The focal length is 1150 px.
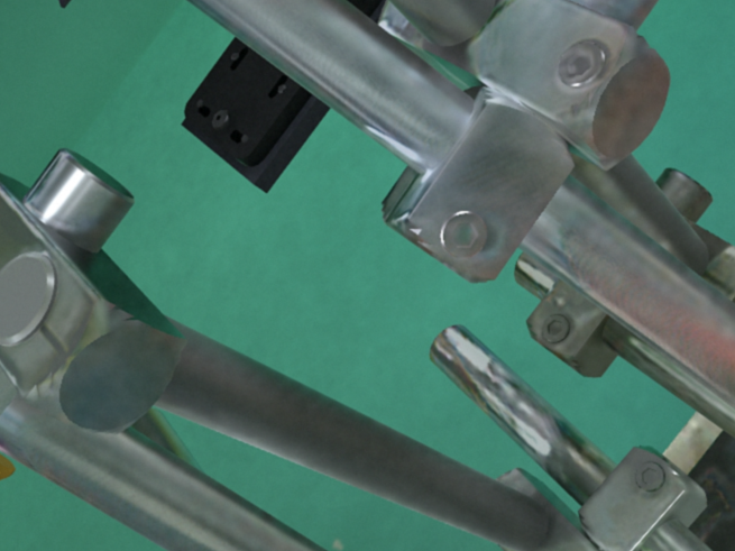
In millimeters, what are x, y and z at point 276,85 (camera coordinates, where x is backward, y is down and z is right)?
(-618, -103, -49)

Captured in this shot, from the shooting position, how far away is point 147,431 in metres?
0.558

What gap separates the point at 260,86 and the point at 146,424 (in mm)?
193

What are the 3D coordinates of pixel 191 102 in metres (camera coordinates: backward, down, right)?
(-0.650, -0.098, -0.101)

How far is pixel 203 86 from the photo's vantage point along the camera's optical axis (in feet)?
2.130

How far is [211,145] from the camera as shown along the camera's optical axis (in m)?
0.643

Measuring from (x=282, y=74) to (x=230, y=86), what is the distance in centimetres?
3.6

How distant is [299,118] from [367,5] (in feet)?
0.229

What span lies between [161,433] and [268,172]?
15.3cm

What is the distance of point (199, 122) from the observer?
2.100ft

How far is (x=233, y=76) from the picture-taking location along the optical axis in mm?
638

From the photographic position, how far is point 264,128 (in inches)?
24.00

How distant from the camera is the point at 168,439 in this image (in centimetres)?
55.3

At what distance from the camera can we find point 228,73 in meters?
0.642

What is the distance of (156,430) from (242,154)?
15.5 centimetres

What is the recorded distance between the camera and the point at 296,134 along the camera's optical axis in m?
0.614

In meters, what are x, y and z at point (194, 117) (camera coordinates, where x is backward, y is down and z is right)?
(-0.644, -0.089, -0.098)
